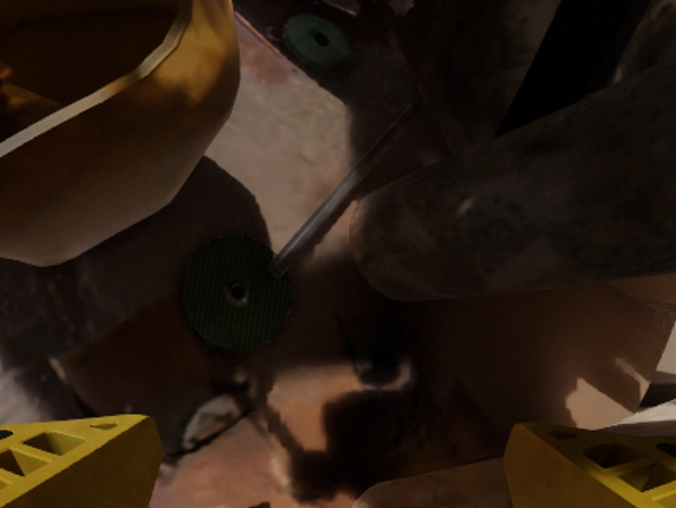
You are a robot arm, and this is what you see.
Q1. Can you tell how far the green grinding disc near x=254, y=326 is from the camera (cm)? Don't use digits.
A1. twenty-five centimetres

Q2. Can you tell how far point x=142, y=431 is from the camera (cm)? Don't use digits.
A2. eight centimetres

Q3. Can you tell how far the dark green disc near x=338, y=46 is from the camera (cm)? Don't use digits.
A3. thirty-four centimetres

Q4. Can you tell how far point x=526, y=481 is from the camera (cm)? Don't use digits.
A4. eight centimetres

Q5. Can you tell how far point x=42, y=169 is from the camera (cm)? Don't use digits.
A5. eight centimetres

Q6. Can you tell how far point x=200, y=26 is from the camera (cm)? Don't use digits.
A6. ten centimetres

